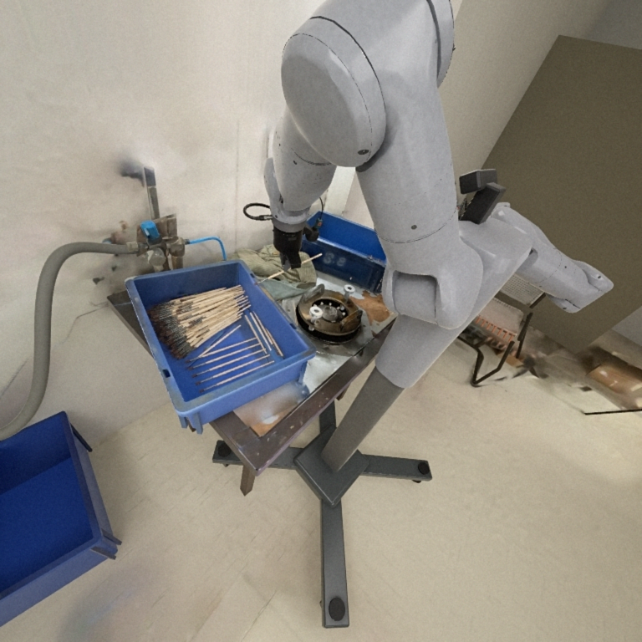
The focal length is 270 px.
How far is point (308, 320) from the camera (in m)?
0.86
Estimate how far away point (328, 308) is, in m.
0.94
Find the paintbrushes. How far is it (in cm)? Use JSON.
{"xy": [180, 310], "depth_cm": 78.4}
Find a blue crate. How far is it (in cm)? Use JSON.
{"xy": [206, 280], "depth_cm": 82.0}
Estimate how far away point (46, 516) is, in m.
1.02
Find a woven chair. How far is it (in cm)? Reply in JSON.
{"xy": [498, 319], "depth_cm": 187.7}
